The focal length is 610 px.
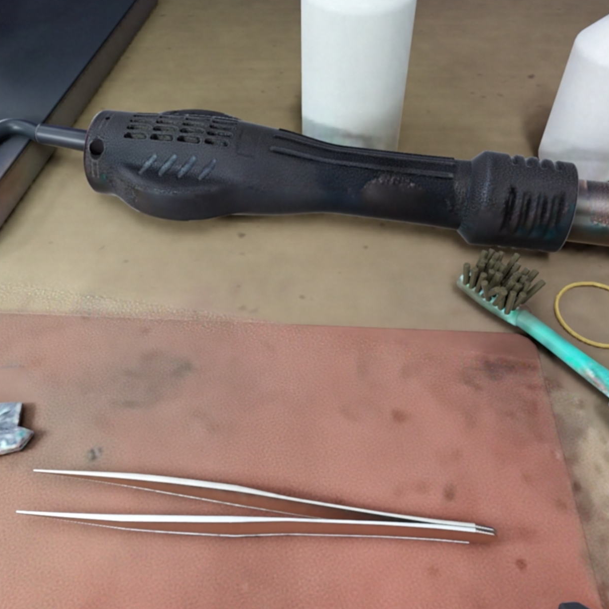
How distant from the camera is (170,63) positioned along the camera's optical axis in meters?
0.325

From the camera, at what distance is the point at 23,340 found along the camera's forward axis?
7.84 inches

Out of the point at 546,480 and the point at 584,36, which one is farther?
the point at 584,36

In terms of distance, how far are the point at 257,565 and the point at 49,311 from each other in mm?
115

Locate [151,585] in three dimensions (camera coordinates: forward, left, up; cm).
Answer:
(14.9, 3.7, -6.8)

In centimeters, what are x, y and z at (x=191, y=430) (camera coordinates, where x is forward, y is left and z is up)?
(17.7, 3.3, -3.7)

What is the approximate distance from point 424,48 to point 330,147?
0.150 metres

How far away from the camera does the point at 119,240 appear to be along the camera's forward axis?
0.235 meters

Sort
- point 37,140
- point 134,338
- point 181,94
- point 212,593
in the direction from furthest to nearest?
point 181,94 > point 37,140 > point 134,338 > point 212,593

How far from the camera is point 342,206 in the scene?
22.4cm

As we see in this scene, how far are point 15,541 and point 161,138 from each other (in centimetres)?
14.0

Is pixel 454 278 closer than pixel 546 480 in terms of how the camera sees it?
No

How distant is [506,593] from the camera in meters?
0.148

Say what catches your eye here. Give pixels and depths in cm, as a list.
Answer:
- teal toothbrush [484,291]: 20.0 cm
- black hot air gun [190,149]: 21.9 cm
- rubber band [595,284]: 21.7 cm
- silver tweezers [438,530]: 15.1 cm
- black hose [23,130]: 24.7 cm

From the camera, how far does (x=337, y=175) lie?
0.715 feet

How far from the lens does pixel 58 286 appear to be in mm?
219

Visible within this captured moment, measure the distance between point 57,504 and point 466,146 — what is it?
8.53 inches

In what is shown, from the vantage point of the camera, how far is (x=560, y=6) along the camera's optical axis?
0.368 meters
